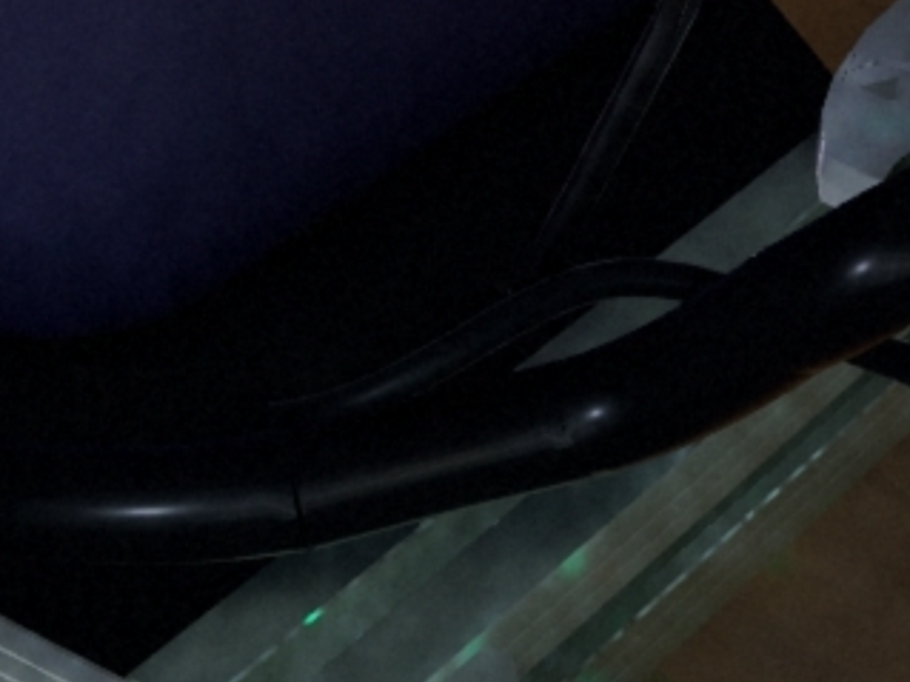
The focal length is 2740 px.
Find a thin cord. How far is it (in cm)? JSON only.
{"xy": [554, 298], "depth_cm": 41.5}
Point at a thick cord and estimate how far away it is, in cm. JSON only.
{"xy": [609, 386], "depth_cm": 40.5}
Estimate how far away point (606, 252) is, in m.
0.549
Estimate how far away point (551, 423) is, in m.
0.409
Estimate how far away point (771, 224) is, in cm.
48.2
